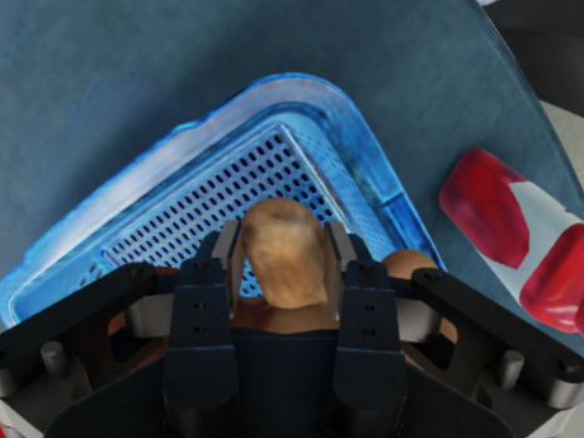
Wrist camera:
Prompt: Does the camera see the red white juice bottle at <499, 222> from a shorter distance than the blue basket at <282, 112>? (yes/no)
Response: No.

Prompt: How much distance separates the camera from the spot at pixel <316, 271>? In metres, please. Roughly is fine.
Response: ~0.15 metres.

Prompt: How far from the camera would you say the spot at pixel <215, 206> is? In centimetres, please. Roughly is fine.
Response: ~31 centimetres.

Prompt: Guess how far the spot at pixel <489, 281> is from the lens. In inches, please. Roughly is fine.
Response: ~15 inches.

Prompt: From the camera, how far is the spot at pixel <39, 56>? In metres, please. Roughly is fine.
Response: ~0.24 metres.

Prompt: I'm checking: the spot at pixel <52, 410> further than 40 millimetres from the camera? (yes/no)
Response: Yes.

